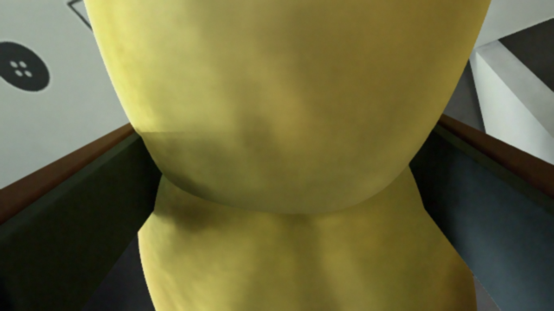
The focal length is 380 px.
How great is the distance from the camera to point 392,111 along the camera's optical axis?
0.206 ft

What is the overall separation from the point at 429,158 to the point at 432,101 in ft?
0.067

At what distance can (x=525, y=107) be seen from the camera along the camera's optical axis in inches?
7.71

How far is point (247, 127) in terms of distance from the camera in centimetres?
6.3

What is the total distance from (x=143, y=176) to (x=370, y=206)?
0.052m

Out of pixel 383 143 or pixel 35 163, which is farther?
pixel 35 163

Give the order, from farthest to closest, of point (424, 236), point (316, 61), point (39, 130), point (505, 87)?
point (39, 130)
point (505, 87)
point (424, 236)
point (316, 61)

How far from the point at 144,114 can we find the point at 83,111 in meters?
0.262

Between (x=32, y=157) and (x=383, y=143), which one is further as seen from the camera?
(x=32, y=157)

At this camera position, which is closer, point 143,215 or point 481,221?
point 481,221

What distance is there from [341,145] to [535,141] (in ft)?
0.607

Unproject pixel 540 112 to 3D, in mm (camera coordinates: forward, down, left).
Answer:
(188, -21, -131)

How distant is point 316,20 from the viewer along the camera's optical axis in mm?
50

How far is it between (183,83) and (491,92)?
0.251 metres

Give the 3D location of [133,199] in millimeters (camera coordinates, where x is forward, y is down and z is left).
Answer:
(82, 10, 31)

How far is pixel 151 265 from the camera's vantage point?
92mm

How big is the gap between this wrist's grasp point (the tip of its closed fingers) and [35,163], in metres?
0.324

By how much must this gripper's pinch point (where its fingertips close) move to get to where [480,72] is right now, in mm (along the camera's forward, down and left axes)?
(155, -55, -139)

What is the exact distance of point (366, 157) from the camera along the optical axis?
0.224 ft

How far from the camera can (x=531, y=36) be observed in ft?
0.893

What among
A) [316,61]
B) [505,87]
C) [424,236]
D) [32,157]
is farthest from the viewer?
[32,157]

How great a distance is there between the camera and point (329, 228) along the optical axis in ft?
0.253

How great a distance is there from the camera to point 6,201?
53 millimetres

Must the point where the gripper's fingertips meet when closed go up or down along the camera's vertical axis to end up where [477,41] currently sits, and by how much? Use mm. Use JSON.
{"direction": "up", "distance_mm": 74}

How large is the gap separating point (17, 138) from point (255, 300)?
336 mm

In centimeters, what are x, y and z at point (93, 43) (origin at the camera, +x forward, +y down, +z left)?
(26.4, -7.8, 12.7)

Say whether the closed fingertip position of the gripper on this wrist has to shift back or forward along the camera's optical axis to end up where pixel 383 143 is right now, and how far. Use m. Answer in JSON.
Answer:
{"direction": "back", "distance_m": 0.041}
